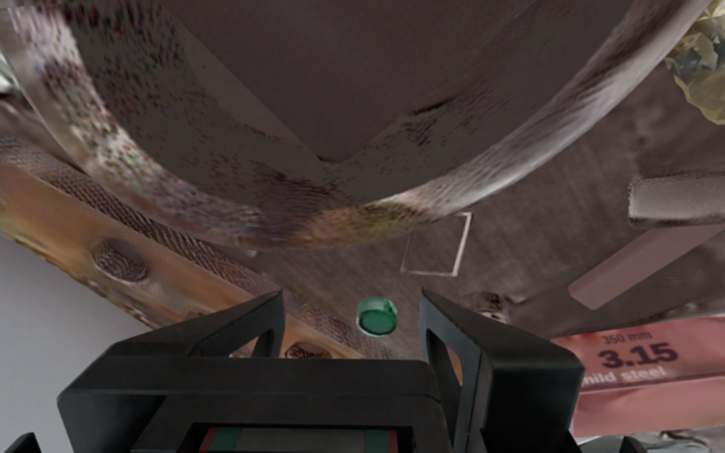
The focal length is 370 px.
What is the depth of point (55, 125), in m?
0.116
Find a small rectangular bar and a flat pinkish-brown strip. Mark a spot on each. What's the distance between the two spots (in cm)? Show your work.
Small rectangular bar: pixel (653, 202), depth ≈ 18.7 cm
Flat pinkish-brown strip: pixel (659, 250), depth ≈ 20.5 cm
Offset in the image plane ≈ 3.1 cm
Depth offset = 20.5 - 18.7 = 1.8 cm
Total distance = √(offset in the image plane² + depth offset²) = √(3.1² + 1.8²) = 3.6 cm
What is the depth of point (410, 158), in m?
0.159
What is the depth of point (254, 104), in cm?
18.5
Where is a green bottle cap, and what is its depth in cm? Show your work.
Pixel: (371, 313)
Edge pixels: (356, 315), (396, 317)
Apparent size = √((396 - 356)² + (317 - 315)²) = 40 px
Actual size ≈ 2.7 cm
Distance = focal length · actual size / apparent size = 370 · 2.7 / 40 = 25.0 cm
